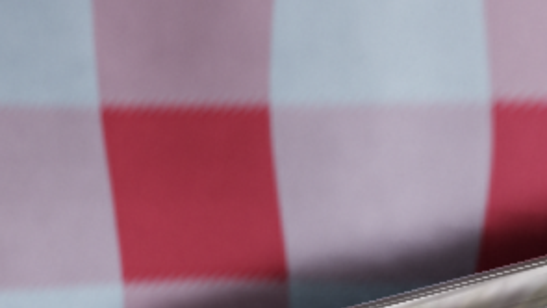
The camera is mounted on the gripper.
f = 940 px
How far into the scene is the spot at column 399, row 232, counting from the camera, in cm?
Roughly 21.7 centimetres from the viewpoint.
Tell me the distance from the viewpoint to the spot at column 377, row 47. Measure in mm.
Approximately 205 millimetres.
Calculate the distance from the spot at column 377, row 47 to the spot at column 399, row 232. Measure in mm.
My estimate is 43 millimetres.
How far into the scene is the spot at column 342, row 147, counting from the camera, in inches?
That's 8.3 inches.
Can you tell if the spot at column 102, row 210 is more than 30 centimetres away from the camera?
no
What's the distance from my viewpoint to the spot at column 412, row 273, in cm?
The camera is 21.9 centimetres from the spot at column 412, row 273.
